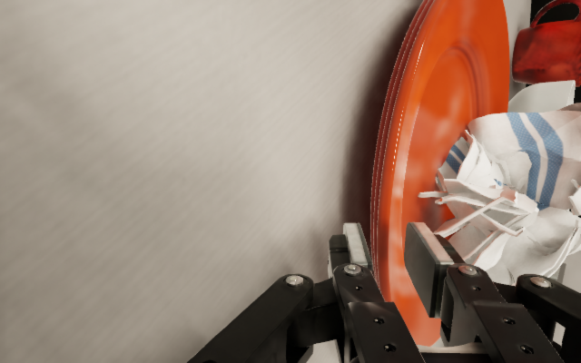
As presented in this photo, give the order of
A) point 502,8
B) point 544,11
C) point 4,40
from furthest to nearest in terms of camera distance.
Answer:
point 544,11
point 502,8
point 4,40

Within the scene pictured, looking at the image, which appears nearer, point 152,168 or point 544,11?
point 152,168

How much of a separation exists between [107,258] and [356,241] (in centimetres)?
8.4

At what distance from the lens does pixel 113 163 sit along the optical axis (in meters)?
0.107

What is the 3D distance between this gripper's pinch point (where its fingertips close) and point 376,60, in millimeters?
109

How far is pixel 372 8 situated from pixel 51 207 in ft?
0.592

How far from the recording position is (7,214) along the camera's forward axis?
89mm

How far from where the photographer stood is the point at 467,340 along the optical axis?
10.1 cm

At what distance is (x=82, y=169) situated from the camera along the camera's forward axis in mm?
101

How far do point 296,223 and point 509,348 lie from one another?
10.9 centimetres

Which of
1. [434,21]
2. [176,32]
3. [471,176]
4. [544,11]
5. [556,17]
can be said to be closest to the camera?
[176,32]

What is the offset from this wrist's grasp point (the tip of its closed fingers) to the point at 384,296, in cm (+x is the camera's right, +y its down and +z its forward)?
(0.9, 3.2, 2.9)

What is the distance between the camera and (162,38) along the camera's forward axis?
113 mm

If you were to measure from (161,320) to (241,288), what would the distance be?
3.7 cm

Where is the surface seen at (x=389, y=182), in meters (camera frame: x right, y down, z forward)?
(0.045, 0.001, 0.174)

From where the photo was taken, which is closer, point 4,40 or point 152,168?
point 4,40

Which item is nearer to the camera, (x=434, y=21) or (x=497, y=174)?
(x=434, y=21)

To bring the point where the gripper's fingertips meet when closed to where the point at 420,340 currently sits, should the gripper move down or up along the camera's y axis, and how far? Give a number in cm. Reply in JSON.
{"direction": "down", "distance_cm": 7.9}

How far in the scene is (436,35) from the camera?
0.194 meters

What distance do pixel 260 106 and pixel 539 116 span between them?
25.3 cm

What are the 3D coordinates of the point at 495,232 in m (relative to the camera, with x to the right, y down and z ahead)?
(0.122, 0.031, 0.228)

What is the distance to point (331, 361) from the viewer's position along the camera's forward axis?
0.762ft

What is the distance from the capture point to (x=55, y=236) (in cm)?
9.8

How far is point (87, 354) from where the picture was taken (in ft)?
0.360

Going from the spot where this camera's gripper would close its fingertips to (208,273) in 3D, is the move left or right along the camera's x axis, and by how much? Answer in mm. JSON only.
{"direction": "left", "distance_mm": 70}

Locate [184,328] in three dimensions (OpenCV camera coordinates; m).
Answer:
(-0.038, 0.053, 0.137)
